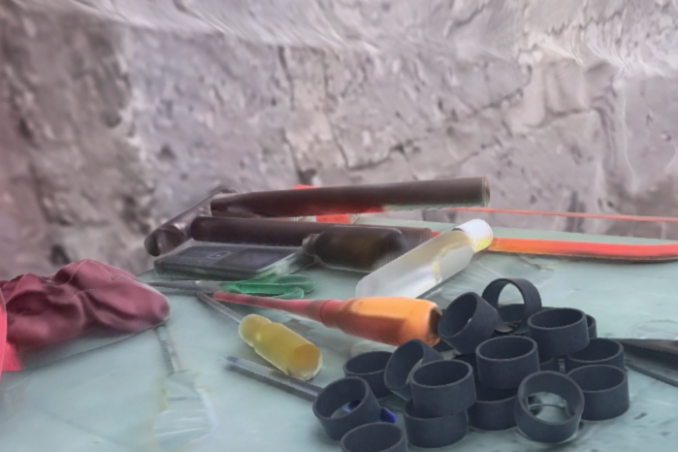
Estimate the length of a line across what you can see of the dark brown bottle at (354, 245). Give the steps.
Actual size ≈ 3.2 cm
Edge pixels: (353, 270), (355, 226)
Size in pixels = √((355 − 353)² + (270 − 226)²) = 44 px
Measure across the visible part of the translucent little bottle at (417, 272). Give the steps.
Actual size ≈ 2.8 cm
Edge pixels: (406, 253), (427, 289)
Size in pixels = √((427 − 406)² + (289 − 253)²) = 42 px
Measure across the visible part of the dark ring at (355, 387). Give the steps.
Actual size ≈ 2.9 cm
Edge pixels: (318, 421), (372, 392)
Size in pixels = √((372 − 318)² + (421 − 392)²) = 61 px
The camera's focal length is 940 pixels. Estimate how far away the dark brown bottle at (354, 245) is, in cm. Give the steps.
Distance from the camera = focal length × actual size / size in pixels = 940 × 3.2 / 44 = 68.4 cm
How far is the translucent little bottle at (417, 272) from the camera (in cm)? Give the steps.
Distance from the camera = focal length × actual size / size in pixels = 940 × 2.8 / 42 = 62.7 cm
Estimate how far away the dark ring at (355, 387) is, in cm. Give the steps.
Distance from the camera = focal length × actual size / size in pixels = 940 × 2.9 / 61 = 44.7 cm
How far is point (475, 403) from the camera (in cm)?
43.7
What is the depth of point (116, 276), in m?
0.675
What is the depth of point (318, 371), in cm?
52.5
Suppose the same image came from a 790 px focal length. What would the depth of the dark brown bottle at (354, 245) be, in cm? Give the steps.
Distance from the camera = focal length × actual size / size in pixels = 790 × 3.2 / 44 = 57.5 cm
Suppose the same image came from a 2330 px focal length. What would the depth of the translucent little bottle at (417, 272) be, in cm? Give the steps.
Distance from the camera = focal length × actual size / size in pixels = 2330 × 2.8 / 42 = 155.3 cm
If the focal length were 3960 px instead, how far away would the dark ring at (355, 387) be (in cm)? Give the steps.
Distance from the camera = focal length × actual size / size in pixels = 3960 × 2.9 / 61 = 188.3 cm
